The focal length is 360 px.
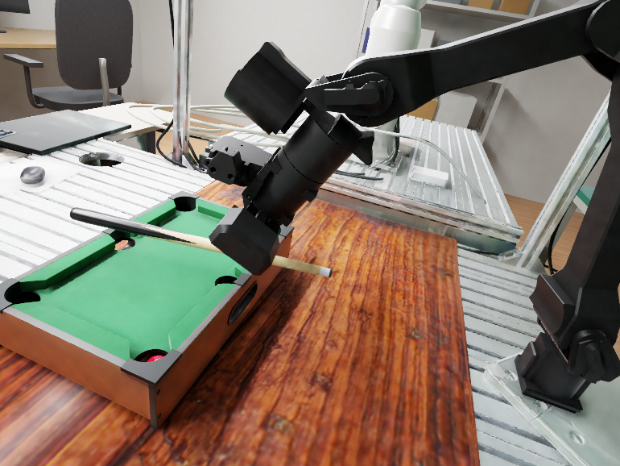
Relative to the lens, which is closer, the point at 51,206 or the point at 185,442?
the point at 185,442

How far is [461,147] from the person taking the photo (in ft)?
4.67

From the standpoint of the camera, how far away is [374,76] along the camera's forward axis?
0.29 metres

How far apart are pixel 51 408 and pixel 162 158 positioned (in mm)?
738

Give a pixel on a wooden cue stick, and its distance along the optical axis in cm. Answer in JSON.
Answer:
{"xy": [87, 218], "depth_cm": 45.6}

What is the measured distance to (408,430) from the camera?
1.369ft

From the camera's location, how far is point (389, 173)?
1.00m

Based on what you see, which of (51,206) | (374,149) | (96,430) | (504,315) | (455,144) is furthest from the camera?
(455,144)

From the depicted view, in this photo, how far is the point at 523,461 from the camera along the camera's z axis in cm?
41.3

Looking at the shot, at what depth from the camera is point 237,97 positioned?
0.33 m

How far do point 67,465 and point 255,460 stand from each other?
0.551 ft

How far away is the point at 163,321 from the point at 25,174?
561 mm

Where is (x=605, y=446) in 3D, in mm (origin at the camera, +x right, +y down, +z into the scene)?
(336, 241, 426)

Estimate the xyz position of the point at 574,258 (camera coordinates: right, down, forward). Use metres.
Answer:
(0.289, 0.027, 0.402)

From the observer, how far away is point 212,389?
1.375 feet

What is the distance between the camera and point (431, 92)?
1.019 feet

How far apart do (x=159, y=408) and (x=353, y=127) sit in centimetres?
33.1
